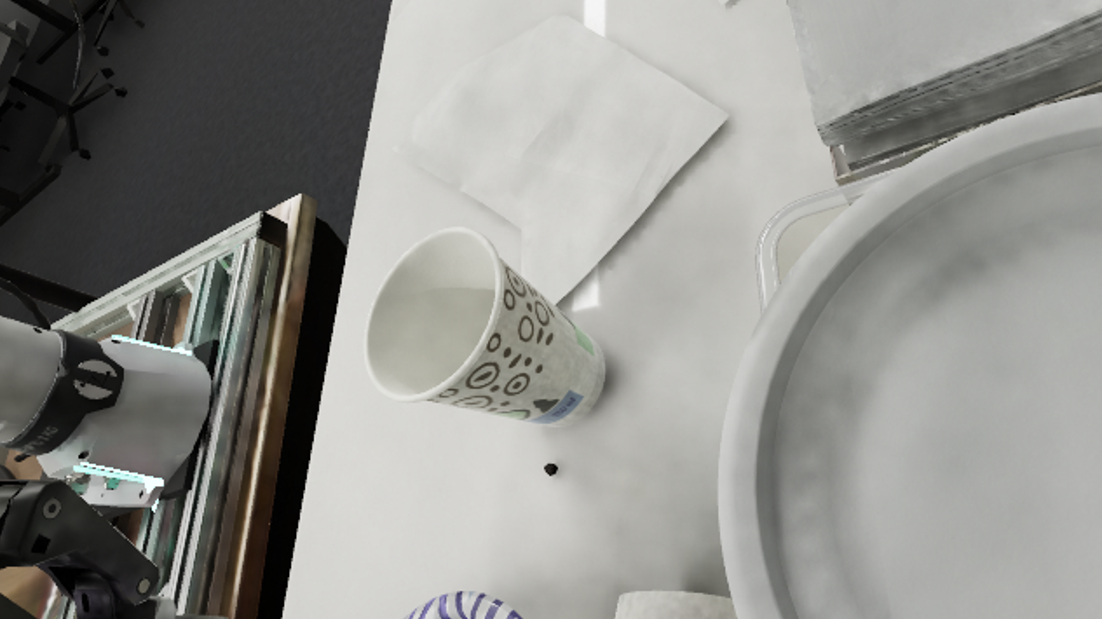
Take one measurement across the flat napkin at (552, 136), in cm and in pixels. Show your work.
Physical size: about 14.6 cm
Edge pixels: (490, 207), (628, 52)
Size in pixels = sqrt((628 - 490)^2 + (207 - 52)^2) = 208 px
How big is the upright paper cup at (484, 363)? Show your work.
Physical size: about 12.3 cm
Edge pixels: (389, 272), (550, 427)
Size in pixels = sqrt((550 - 389)^2 + (427 - 272)^2) = 223 px
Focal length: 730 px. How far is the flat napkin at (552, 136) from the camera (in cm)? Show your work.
Depth = focal length * physical size / size in pixels = 730 * 14.6 / 208 = 51.2 cm
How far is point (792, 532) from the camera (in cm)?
22.1
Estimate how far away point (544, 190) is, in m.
0.509
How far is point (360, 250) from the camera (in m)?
0.606
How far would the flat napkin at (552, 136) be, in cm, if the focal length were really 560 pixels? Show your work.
Depth = focal length * physical size / size in pixels = 560 * 14.6 / 208 = 39.3 cm
